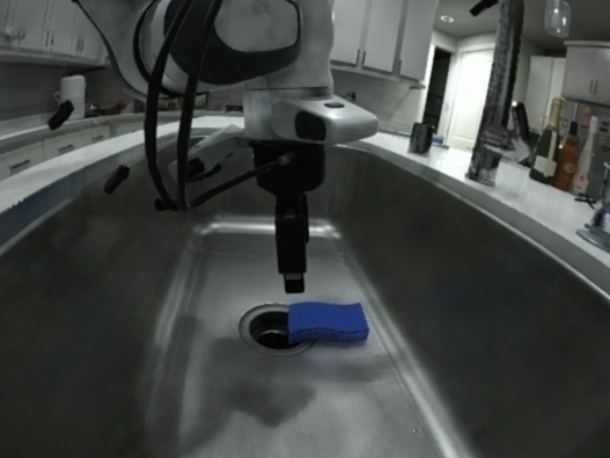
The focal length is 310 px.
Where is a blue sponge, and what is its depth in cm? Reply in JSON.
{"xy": [351, 328], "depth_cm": 41.5}
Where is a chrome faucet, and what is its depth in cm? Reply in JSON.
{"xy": [494, 132], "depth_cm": 33.6}
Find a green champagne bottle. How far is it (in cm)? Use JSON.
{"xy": [544, 171], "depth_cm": 81.4}
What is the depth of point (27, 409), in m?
0.108
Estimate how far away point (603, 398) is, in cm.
14.9
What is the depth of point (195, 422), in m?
0.270
